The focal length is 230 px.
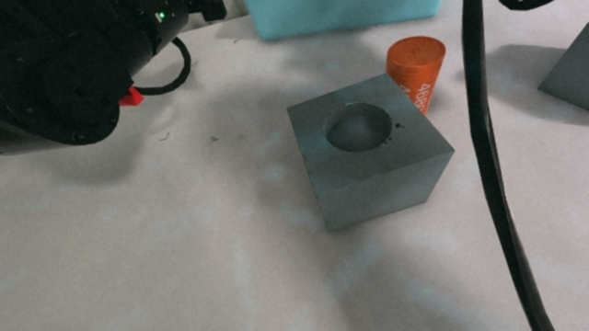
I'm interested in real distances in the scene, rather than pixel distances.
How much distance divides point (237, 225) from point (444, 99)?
275 millimetres

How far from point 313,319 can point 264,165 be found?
163mm

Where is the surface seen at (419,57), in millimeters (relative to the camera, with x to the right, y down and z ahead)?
(105, -91, 192)

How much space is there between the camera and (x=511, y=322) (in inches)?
5.97

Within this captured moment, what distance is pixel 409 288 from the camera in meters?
0.174

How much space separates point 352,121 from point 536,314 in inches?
5.94

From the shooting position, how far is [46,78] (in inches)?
4.59

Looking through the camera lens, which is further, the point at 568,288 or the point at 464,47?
the point at 568,288

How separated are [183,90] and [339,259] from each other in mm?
391

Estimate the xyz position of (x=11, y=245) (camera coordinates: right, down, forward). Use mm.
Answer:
(-370, 105, 297)

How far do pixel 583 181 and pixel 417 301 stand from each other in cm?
17.2

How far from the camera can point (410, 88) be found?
204 millimetres

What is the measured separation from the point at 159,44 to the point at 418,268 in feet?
0.959

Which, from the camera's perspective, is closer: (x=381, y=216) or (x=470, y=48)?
(x=470, y=48)

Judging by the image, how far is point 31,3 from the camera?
0.410 ft

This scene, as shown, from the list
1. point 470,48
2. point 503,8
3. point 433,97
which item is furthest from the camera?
point 503,8

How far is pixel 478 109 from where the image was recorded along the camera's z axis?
0.293 ft

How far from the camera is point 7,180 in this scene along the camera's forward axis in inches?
15.12

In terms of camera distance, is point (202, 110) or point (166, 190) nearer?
point (166, 190)

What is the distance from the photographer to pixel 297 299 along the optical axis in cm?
18.8

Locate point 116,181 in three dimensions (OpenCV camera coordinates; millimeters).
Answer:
(-250, 23, 320)

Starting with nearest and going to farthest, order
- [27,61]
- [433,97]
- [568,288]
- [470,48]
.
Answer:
1. [470,48]
2. [27,61]
3. [568,288]
4. [433,97]

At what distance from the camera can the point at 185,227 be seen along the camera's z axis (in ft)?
0.825
